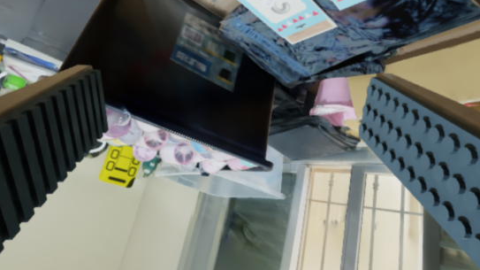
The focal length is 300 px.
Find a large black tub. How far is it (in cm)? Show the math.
Pixel: (186, 68)
Endpoints: (90, 16), (269, 128)
Size in the image = √((269 - 90)² + (128 - 16)²) = 211 px
Actual size ≈ 52.5 cm
Distance from the camera = focal length × actual size / size in the image = 300 × 52.5 / 211 = 74.6 cm
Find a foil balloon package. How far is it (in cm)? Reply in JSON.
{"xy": [307, 34], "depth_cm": 69.5}
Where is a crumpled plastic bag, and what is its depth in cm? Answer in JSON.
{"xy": [365, 22], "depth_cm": 63.0}
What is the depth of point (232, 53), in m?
0.815
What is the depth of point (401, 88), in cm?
7.3
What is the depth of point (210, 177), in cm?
172.8
